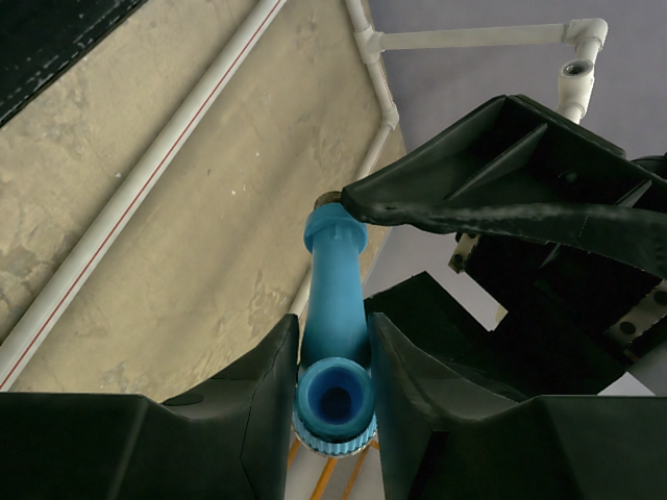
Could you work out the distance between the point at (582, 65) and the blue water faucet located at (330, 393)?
around 21.8 inches
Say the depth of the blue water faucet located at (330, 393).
around 4.7 inches
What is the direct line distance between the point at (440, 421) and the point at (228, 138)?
around 21.0 inches
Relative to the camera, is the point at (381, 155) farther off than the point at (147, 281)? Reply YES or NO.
YES
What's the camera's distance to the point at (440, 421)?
around 2.5 inches
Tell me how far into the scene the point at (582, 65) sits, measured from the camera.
around 19.4 inches
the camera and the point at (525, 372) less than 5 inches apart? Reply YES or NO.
NO
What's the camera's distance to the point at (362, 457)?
around 29.4 inches
